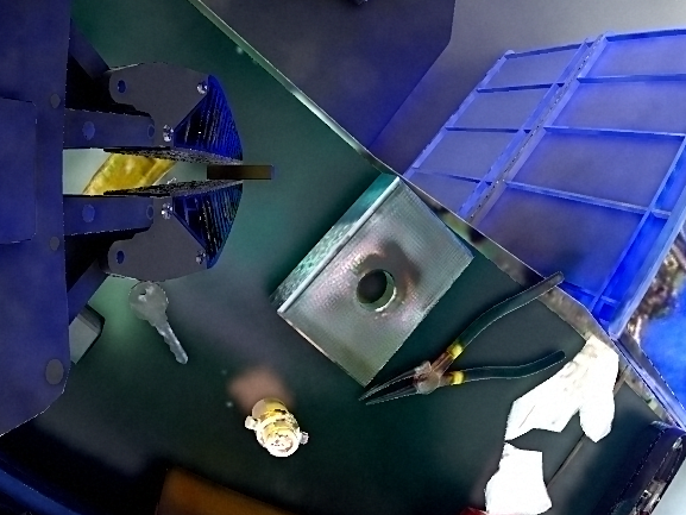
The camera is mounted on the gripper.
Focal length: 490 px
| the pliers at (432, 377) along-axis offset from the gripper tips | 12.9 cm |
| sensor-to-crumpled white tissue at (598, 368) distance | 40.7 cm |
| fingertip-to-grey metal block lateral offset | right 4.0 cm |
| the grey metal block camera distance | 26.7 cm |
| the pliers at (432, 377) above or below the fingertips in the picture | below |
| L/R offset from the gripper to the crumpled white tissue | right 23.1 cm |
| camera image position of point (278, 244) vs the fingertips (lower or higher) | lower |
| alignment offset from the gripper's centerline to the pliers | right 7.9 cm and down 14.3 cm |
